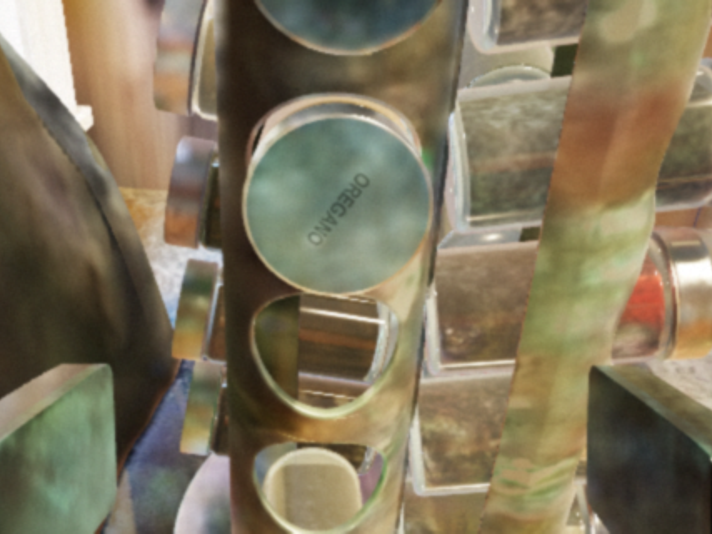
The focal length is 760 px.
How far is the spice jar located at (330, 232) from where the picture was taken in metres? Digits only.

0.176

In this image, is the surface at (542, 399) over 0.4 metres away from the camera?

no

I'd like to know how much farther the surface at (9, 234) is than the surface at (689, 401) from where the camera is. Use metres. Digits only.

0.329

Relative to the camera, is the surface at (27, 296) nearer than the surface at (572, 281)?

no

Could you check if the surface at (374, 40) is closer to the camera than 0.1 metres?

no

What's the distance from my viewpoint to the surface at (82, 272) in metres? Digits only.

0.492

